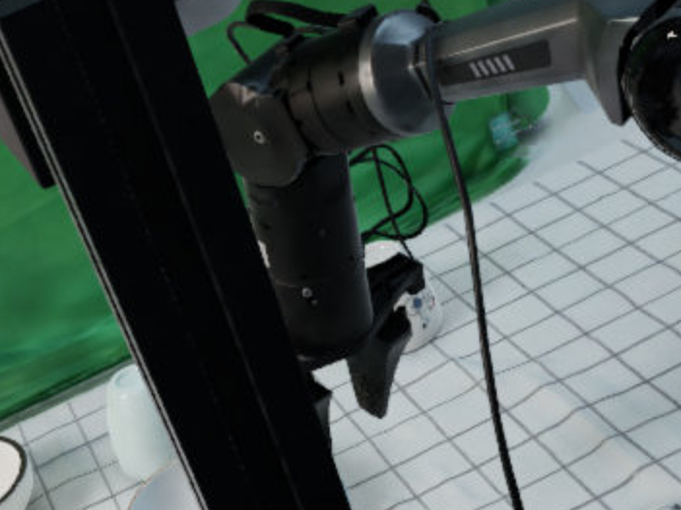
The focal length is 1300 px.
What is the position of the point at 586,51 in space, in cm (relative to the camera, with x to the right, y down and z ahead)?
(9.1, -7.5, 50.5)

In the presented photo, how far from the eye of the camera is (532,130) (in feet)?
4.284

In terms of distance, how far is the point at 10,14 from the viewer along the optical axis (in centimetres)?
22.0

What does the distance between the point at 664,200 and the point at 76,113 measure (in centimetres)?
96.2

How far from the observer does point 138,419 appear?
3.182 ft

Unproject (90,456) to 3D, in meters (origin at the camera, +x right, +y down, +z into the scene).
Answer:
(-0.202, 0.163, 1.035)

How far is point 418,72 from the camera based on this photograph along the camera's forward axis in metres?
0.578

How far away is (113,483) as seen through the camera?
99.9 cm

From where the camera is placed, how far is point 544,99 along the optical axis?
1.277 m

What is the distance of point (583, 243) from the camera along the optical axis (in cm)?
111.5

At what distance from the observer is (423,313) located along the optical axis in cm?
104.1

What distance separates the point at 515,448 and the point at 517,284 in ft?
0.673

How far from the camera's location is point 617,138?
1.248 metres

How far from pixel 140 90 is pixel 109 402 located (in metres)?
0.767

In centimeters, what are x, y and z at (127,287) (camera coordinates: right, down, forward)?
(-4.1, 0.6, 24.8)

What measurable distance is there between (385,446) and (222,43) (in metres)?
0.371

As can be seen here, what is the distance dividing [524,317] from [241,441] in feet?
2.582
